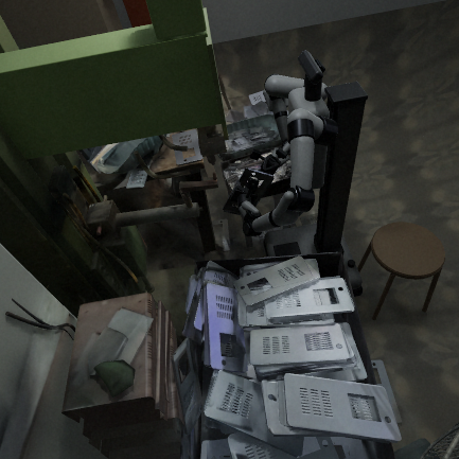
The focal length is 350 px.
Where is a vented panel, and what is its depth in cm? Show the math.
Position in the image: (294, 408)
Opposite edges: (285, 400), (394, 415)
Size in pixels = √((394 - 285)² + (415 - 400)²) = 110 px
Actual size ≈ 27.8 cm
Distance from the camera = focal length × actual size / size in pixels = 350 × 27.8 / 110 = 88.5 cm
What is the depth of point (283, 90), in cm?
140.4
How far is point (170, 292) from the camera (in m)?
2.146
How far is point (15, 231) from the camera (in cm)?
119.6
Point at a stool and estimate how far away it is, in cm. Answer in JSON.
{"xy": [403, 249], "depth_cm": 170.2}
